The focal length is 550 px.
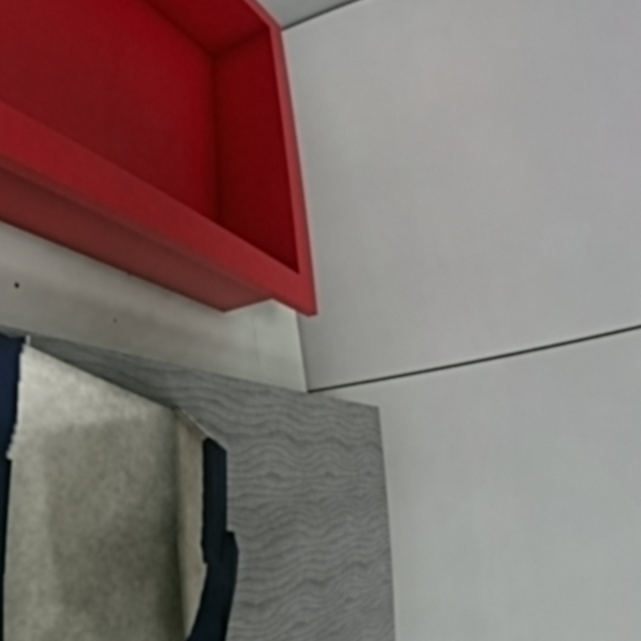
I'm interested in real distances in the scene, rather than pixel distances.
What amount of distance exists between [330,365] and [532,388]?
0.587 feet

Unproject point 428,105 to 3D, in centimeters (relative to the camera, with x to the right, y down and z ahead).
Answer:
(10.7, -20.0, 49.0)

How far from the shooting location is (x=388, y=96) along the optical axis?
1.662 ft

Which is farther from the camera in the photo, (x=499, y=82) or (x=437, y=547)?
(x=499, y=82)

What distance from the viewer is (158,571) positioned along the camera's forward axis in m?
0.173

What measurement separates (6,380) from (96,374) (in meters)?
0.041

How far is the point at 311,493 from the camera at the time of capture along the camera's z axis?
0.296 metres

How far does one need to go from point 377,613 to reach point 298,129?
445 millimetres

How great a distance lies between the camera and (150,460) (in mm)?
185

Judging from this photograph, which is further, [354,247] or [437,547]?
[354,247]

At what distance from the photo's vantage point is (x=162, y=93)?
0.377 m

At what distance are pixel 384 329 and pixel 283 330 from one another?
89 mm

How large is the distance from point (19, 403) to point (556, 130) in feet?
1.524

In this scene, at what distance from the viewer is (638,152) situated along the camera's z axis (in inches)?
16.20

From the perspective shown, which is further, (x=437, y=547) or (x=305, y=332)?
(x=305, y=332)

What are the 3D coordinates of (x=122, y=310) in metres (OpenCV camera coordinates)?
(-0.112, -0.006, 0.300)

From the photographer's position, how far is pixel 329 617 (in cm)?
28.5

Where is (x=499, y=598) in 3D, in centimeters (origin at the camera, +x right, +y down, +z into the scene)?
(15.6, 22.6, 40.5)

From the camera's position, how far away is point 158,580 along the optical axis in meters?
0.172

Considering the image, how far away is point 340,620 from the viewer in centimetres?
29.6

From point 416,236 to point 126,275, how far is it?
267 millimetres
